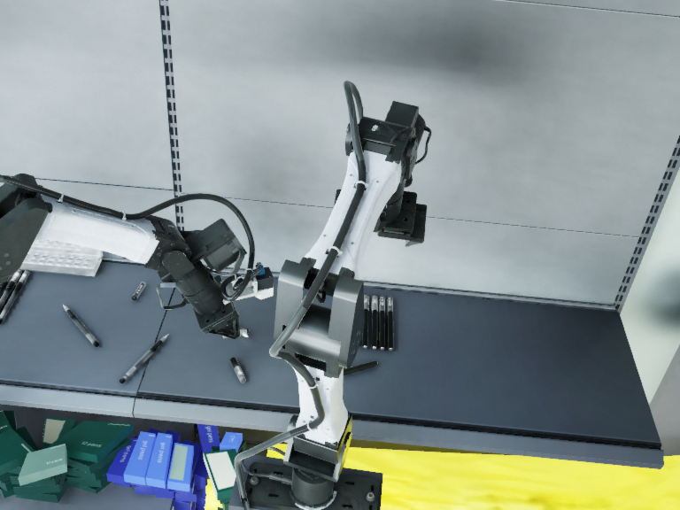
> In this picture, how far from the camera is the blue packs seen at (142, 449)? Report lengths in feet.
About 5.4 ft.
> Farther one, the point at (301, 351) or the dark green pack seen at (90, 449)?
The dark green pack seen at (90, 449).
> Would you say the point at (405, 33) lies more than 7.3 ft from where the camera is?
No.
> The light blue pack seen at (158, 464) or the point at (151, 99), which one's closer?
The point at (151, 99).
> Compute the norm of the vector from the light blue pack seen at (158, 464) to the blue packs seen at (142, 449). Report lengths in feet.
About 0.2 ft.
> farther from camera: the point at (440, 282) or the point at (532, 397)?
The point at (440, 282).
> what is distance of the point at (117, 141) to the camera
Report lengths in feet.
About 4.6 ft.
